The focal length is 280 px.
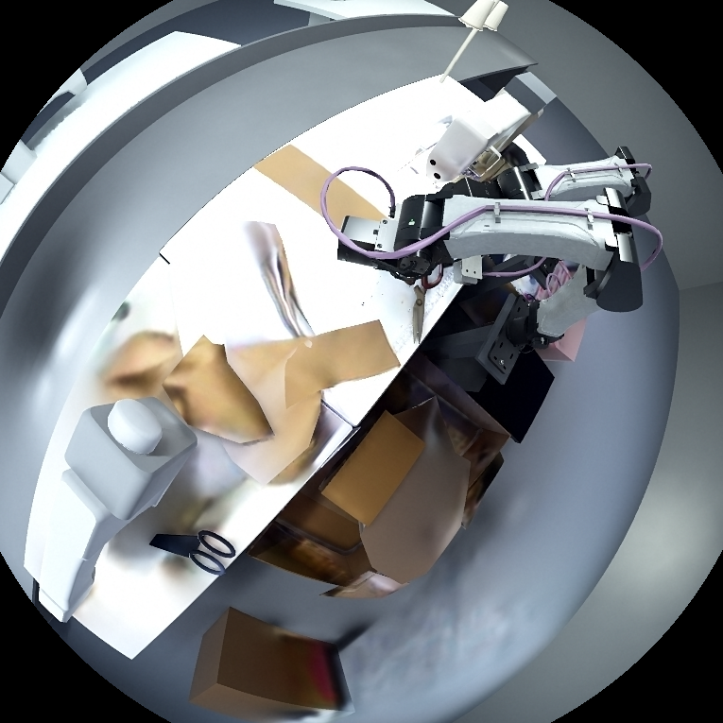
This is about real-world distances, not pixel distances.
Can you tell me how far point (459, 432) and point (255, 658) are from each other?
156.3 cm

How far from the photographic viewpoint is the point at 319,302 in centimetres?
51.6

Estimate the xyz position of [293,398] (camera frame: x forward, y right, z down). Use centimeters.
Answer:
(48.7, -12.1, 6.6)

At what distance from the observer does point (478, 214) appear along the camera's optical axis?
0.238 m

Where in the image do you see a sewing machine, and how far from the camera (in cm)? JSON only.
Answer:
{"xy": [497, 120], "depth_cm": 36.4}

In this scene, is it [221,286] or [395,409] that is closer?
[221,286]

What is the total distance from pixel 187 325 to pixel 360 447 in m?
0.499

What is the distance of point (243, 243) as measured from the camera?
18.68 inches

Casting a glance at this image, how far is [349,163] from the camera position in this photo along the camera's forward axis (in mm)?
538

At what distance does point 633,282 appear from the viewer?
176mm

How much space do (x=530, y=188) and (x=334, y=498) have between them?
79.6 centimetres

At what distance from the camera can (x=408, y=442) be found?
0.733 meters

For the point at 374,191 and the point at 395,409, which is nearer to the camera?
the point at 374,191

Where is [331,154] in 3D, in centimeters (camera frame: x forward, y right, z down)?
(52.9, -7.0, -48.2)

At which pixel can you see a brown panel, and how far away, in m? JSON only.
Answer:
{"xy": [366, 482], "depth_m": 0.701}

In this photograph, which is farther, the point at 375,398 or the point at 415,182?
the point at 415,182

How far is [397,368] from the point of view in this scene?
54.7 cm

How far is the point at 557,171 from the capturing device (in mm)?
289

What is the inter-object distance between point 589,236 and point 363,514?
2.533 feet
